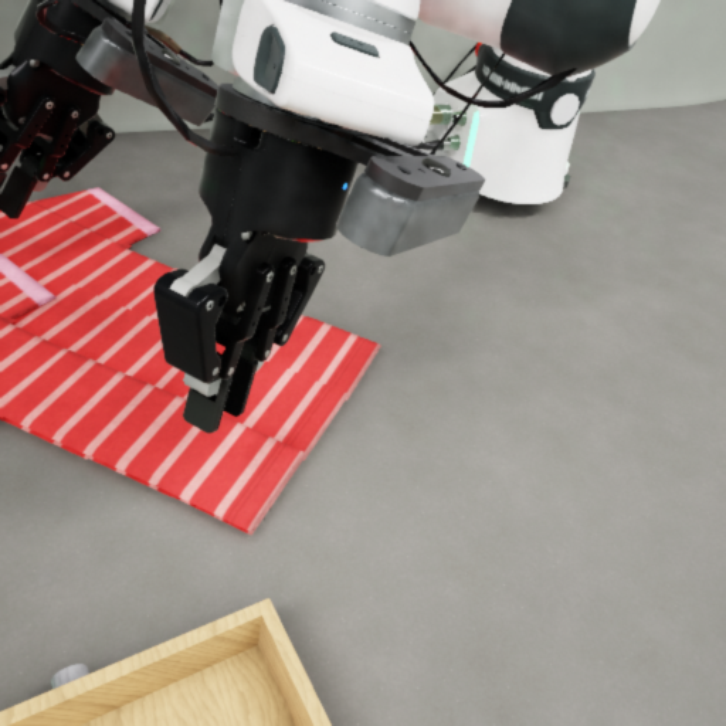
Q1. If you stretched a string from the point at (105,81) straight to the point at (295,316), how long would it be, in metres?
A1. 0.194 metres

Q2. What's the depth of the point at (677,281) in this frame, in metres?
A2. 0.786 metres

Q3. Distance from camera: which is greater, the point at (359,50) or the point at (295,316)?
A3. the point at (295,316)

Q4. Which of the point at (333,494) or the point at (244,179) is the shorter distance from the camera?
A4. the point at (244,179)

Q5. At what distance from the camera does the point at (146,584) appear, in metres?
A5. 0.431 metres

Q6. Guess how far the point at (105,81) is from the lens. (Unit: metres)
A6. 0.448 metres

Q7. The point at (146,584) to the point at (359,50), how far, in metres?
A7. 0.327 metres

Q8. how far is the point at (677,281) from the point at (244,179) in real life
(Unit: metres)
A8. 0.609 metres

